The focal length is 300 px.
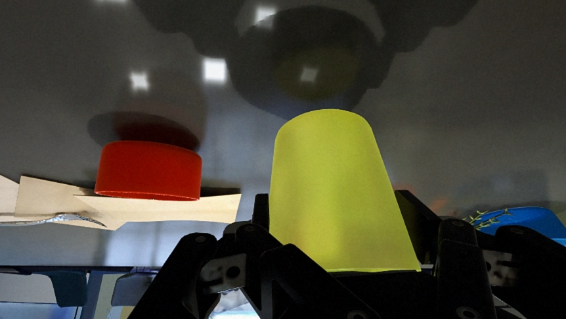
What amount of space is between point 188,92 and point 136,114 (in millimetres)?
45

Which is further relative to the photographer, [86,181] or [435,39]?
[86,181]

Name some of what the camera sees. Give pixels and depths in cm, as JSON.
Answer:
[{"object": "orange-red container", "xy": [163, 181], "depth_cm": 19.0}]

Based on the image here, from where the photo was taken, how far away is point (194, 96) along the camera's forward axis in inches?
7.18

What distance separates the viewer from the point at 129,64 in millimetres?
157

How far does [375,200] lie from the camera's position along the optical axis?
133mm

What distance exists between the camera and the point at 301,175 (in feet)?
0.466

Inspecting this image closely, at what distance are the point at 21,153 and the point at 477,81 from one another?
0.334m

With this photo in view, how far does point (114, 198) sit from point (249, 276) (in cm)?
23.2

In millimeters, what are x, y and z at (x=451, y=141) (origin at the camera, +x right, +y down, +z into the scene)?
(133, -14, 245)

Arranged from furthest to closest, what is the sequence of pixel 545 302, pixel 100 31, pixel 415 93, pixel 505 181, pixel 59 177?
pixel 505 181 > pixel 59 177 > pixel 415 93 > pixel 100 31 > pixel 545 302

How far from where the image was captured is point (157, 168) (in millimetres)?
189

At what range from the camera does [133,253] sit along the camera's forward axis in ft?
2.099

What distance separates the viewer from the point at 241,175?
0.291m

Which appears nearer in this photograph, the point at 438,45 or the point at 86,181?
the point at 438,45

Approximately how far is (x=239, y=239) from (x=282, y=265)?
1.12 inches

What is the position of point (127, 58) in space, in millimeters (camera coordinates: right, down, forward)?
(-81, -52, 153)

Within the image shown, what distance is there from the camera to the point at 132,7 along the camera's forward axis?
129 millimetres
